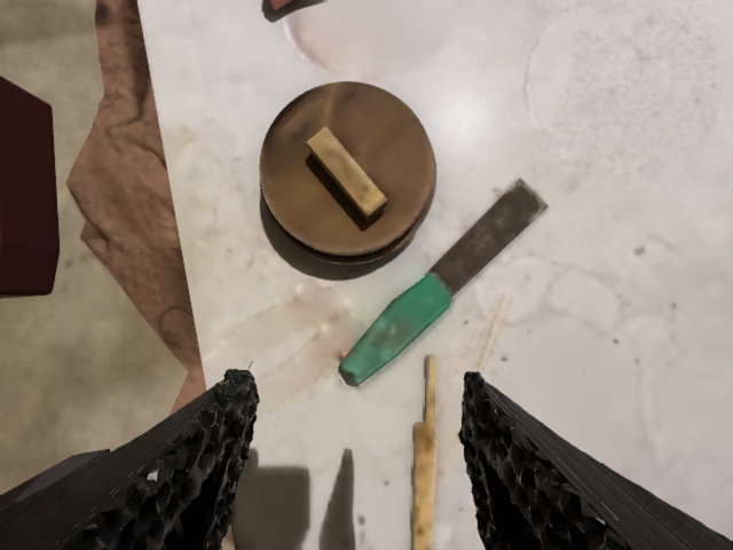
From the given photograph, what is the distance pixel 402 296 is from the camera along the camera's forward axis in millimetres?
235

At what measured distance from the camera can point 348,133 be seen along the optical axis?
0.716 ft

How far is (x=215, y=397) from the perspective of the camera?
0.075m

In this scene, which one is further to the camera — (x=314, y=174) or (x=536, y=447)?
(x=314, y=174)

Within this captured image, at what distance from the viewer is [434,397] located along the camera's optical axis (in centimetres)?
23.8

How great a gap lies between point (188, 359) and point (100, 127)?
0.954 feet

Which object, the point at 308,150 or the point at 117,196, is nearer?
the point at 308,150

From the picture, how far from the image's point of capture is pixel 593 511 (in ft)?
0.152

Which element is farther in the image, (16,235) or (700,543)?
(16,235)

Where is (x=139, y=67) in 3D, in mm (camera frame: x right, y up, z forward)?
(-270, 247, 419)

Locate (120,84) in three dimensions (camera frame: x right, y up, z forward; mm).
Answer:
(-293, 227, 421)

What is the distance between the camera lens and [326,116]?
0.219 metres

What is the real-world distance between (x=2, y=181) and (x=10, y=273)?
0.308 feet

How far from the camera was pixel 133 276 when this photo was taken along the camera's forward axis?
411 millimetres

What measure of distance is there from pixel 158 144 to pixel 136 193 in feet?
0.199

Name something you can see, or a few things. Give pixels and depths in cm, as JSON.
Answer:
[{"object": "notched wooden stick", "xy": [419, 520], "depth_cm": 23.5}, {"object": "green handled scraper", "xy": [391, 332], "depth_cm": 23.4}, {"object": "brown round disc", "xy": [344, 211], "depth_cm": 21.6}]

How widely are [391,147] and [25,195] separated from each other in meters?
0.420

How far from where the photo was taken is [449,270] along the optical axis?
0.241 meters
